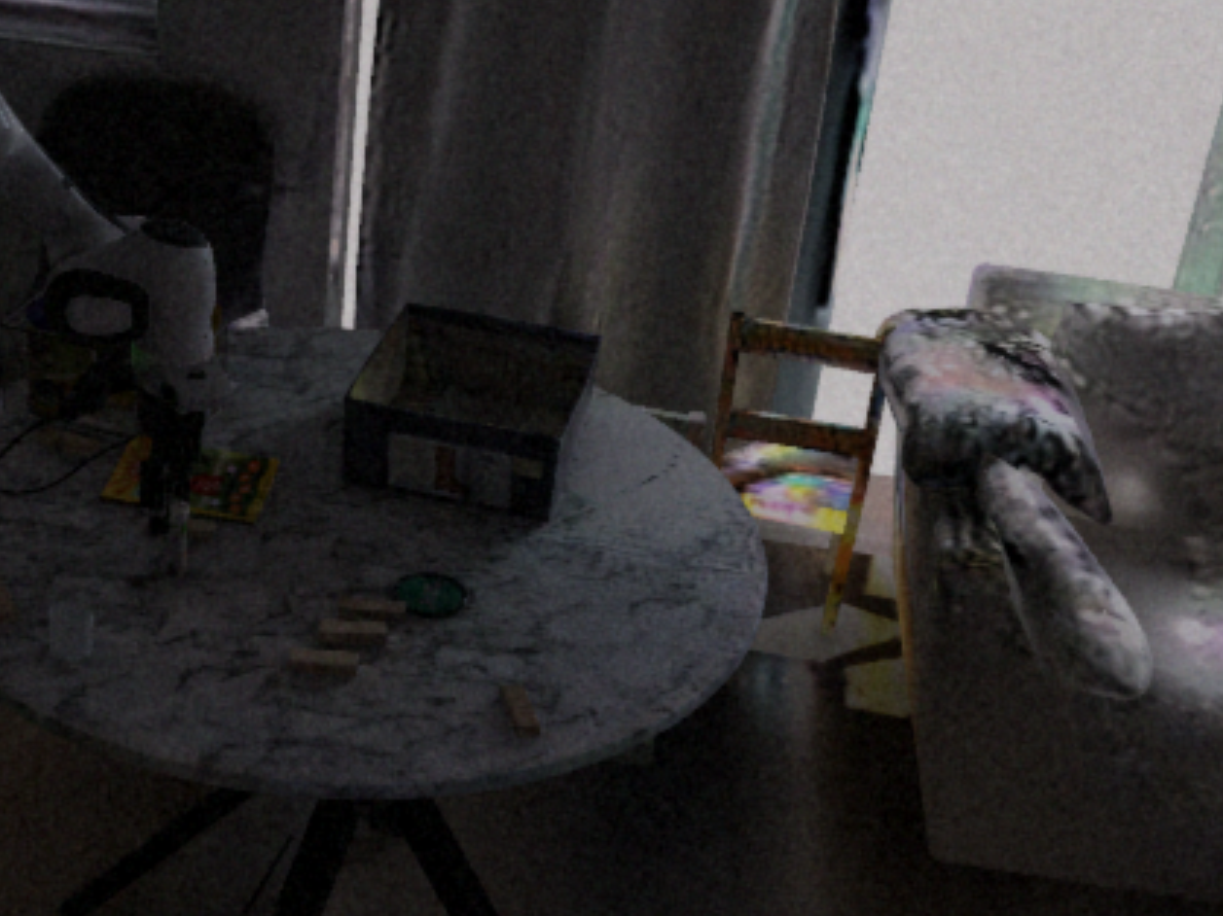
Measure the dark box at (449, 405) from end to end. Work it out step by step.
True span ≈ 29.9 cm
Opposite edges: (350, 387), (583, 430)
Span in pixels = √((583 − 350)² + (430 − 387)²) = 237 px
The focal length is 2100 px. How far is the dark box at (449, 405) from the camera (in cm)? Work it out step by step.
Distance = focal length × true span / span in pixels = 2100 × 29.9 / 237 = 264.9 cm
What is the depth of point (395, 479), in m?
2.596
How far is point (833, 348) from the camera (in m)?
3.492
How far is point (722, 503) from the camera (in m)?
2.657
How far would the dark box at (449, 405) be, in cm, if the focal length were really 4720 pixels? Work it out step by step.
Distance = focal length × true span / span in pixels = 4720 × 29.9 / 237 = 595.5 cm
